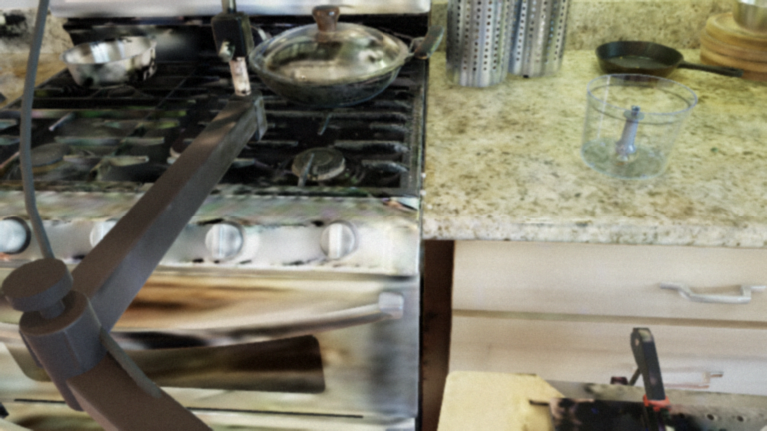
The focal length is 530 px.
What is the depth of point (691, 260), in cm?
68.1
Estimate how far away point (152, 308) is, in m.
0.718
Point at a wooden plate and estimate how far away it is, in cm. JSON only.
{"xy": [750, 52], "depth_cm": 94.8}
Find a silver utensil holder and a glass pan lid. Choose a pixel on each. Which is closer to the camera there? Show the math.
Silver utensil holder: at (458, 73), depth ≈ 99.4 cm
Glass pan lid: at (285, 57), depth ≈ 83.3 cm
Compare the depths: 83.3 < 99.4
Closer to the camera: glass pan lid
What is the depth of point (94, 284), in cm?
22.3
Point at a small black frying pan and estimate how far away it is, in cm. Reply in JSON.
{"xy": [655, 62], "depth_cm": 106.0}
